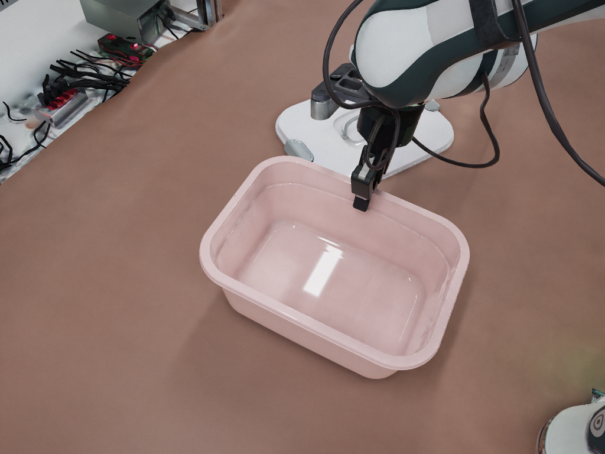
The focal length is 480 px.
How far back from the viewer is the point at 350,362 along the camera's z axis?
0.65 metres

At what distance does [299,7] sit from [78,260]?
0.81 metres

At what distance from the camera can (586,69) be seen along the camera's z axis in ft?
3.73

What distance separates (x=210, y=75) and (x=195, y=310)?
1.783 feet

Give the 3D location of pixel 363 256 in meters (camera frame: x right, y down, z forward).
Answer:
(0.102, 0.049, 0.800)

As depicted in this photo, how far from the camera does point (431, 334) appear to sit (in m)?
0.58

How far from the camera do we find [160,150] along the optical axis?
0.91m

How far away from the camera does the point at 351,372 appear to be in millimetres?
703

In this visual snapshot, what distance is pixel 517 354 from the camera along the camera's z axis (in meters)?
0.73

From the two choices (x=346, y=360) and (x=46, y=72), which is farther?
(x=46, y=72)

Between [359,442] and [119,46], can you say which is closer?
[359,442]

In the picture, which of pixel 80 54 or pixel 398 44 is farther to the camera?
pixel 80 54

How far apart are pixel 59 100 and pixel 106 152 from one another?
0.485ft

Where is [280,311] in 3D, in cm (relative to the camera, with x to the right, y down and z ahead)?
(-2.7, 10.3, 58.6)

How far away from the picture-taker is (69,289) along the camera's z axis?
744 millimetres

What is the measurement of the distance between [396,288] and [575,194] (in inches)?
16.95

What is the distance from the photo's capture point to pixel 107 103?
3.184 feet

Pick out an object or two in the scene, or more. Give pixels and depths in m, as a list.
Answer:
- light pink box (308, 249): 0.803 m
